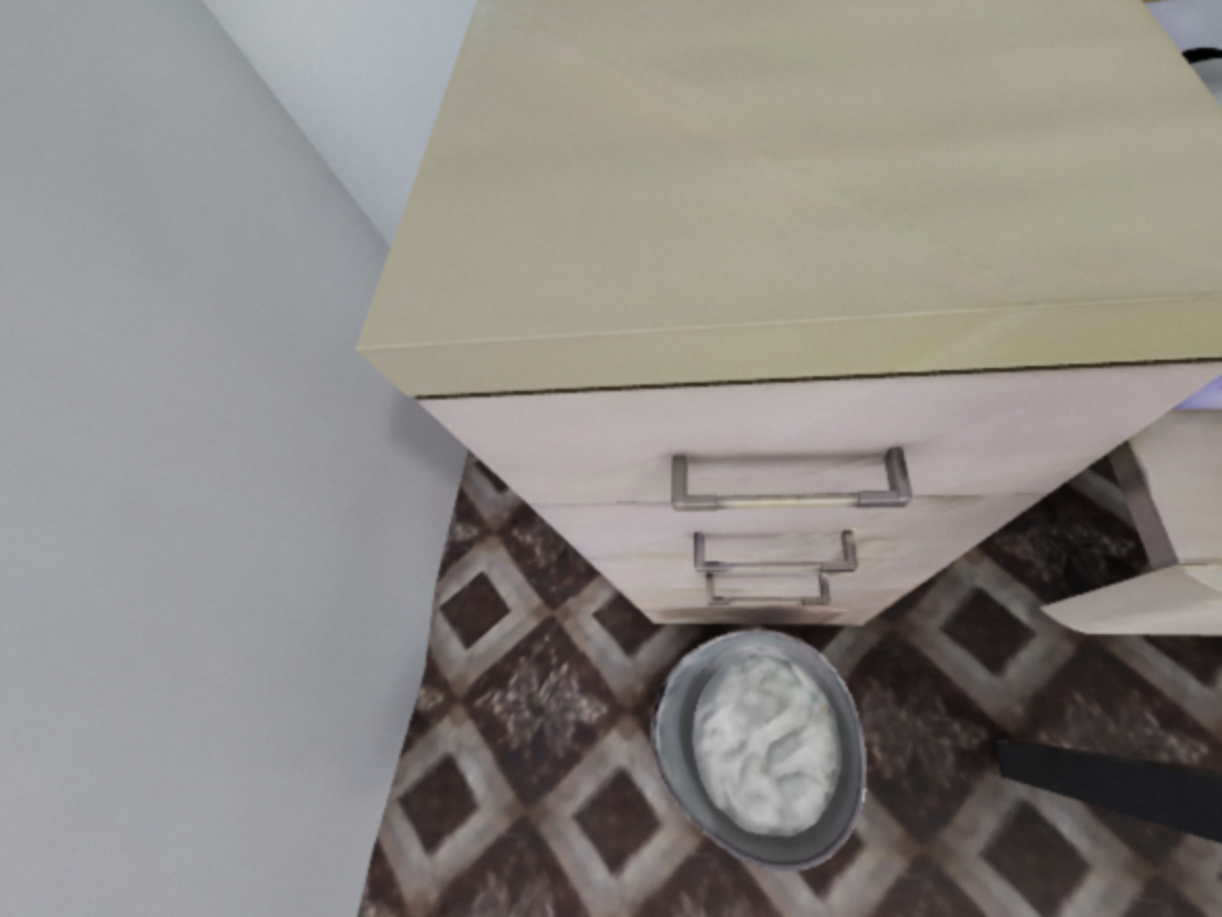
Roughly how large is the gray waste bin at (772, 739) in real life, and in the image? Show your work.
Real span ≈ 22.2 cm
Opposite edges: (673, 797), (854, 707)
Span in pixels = sqrt((854 - 673)^2 + (797 - 707)^2) = 202 px
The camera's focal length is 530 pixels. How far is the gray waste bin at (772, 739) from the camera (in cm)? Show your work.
Depth = focal length * real span / span in pixels = 530 * 22.2 / 202 = 58.2 cm
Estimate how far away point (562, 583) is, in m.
0.927
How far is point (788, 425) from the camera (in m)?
0.235
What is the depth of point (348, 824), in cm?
73.3
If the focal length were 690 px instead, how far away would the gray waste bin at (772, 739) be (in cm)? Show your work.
Depth = focal length * real span / span in pixels = 690 * 22.2 / 202 = 75.8 cm
